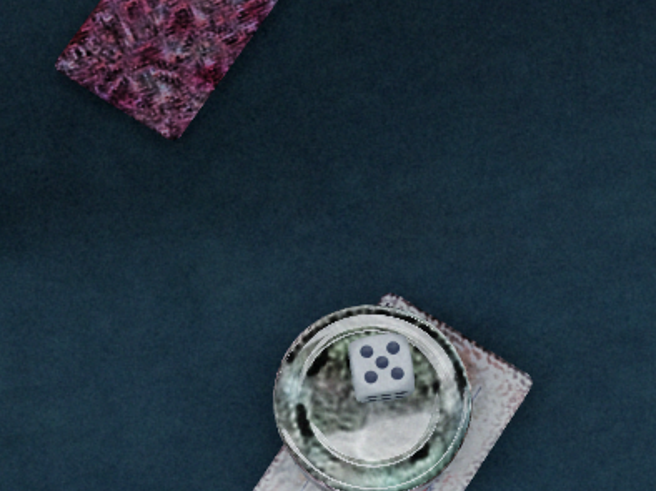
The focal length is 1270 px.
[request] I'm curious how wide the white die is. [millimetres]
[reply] 18 millimeters
